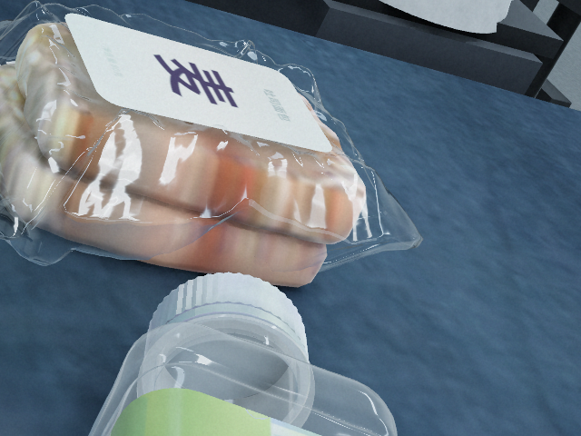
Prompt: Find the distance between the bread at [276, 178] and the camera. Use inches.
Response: 14.4

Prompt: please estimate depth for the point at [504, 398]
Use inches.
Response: 15.7

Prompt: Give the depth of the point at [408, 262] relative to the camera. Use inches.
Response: 17.5

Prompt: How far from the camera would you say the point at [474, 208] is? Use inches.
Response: 20.0

